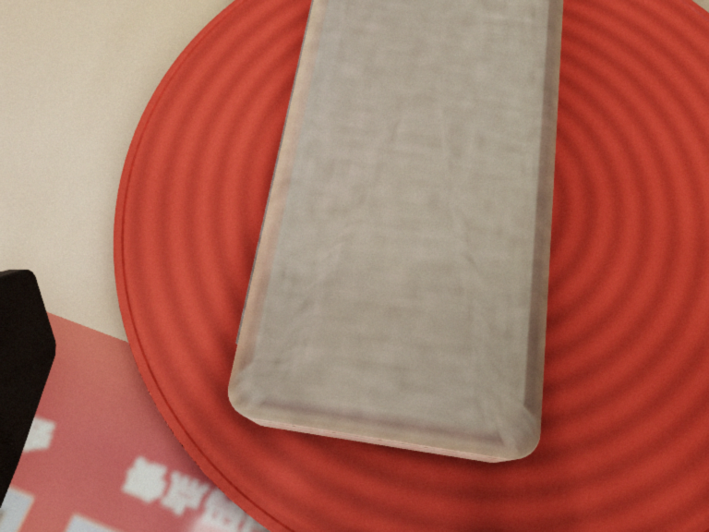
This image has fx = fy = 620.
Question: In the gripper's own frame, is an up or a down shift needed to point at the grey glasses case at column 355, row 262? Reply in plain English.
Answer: In gripper coordinates, the vertical direction toward the grey glasses case at column 355, row 262 is down.

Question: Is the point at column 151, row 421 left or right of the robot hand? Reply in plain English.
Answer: Horizontally, the point at column 151, row 421 is offset from the gripper to the left.

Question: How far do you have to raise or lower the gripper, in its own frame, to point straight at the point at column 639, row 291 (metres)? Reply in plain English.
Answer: The up/down move of the end effector in its own frame that lines it up with the point at column 639, row 291 is 0.029 metres down.

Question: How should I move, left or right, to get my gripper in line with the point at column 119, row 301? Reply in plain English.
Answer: To line up with the point at column 119, row 301, the gripper must shift left.

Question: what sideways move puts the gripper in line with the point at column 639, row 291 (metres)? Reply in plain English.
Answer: The side-to-side move that centers the gripper on the point at column 639, row 291 is 0.061 metres to the right.

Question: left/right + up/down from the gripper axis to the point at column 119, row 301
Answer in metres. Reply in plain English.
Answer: The alignment correction needed for the point at column 119, row 301 in gripper coordinates is 0.061 metres to the left and 0.031 metres down.

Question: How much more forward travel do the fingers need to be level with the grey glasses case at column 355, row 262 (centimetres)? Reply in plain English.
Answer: Depth-wise, along the approach, the grey glasses case at column 355, row 262 lies in front of the fingers by 3.1 centimetres.

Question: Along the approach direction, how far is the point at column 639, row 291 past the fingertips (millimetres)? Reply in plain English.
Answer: Depth-wise, along the approach, the point at column 639, row 291 lies in front of the fingers by 49 millimetres.

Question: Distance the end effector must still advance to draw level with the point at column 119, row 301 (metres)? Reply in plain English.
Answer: The approach depth from the fingertips to the point at column 119, row 301 is about 0.048 metres.

